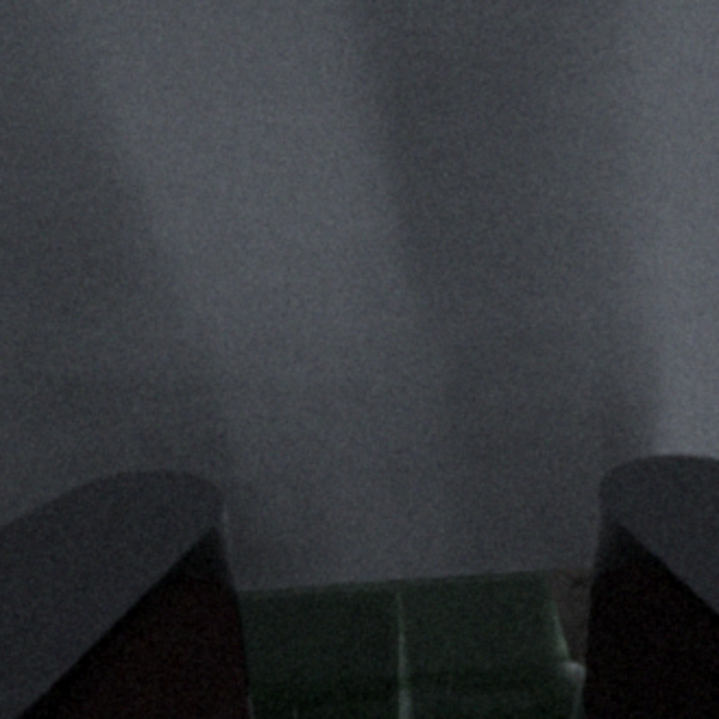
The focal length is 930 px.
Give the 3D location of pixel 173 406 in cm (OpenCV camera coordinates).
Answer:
(-3.4, 0.9, 17.4)

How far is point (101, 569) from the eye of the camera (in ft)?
0.311

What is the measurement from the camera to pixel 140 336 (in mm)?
165

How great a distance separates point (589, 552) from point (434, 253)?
8.4 cm

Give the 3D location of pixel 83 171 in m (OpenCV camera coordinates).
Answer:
(-0.042, -0.028, 0.148)

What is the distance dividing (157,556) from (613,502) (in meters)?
0.050

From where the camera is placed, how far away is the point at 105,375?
16.9 centimetres

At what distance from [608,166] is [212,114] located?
0.062 meters

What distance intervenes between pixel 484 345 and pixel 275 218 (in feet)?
0.145

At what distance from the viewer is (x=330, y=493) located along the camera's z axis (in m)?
0.188

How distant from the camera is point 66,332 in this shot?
164 millimetres

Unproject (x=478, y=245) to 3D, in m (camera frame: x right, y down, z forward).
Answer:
(0.020, -0.019, 0.158)

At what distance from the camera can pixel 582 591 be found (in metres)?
0.140

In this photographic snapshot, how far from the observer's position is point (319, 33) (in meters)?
0.138

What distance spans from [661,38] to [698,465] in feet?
0.222

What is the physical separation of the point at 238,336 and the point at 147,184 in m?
0.031

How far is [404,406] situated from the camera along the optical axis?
176mm

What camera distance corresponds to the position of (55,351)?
6.53 inches
